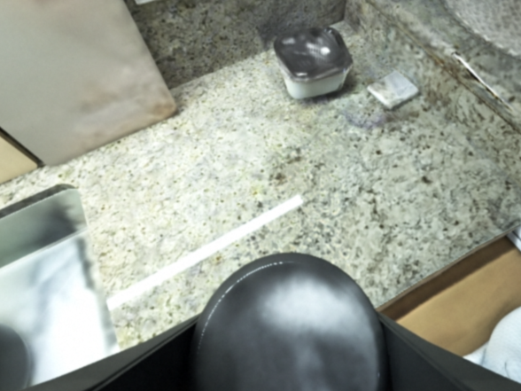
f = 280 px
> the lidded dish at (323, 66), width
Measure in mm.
135 mm
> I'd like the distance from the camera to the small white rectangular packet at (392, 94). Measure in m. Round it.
0.56 m
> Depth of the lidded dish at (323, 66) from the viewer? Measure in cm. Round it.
52 cm
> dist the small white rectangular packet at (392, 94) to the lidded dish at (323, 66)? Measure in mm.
148 mm
